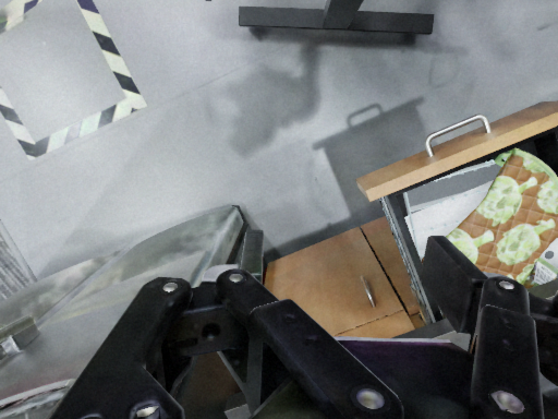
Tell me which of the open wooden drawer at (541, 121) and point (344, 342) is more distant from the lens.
the open wooden drawer at (541, 121)
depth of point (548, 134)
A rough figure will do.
25 in
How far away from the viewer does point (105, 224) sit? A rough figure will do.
59 in
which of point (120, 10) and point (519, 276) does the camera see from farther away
point (120, 10)
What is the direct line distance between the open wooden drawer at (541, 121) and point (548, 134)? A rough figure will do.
2 in
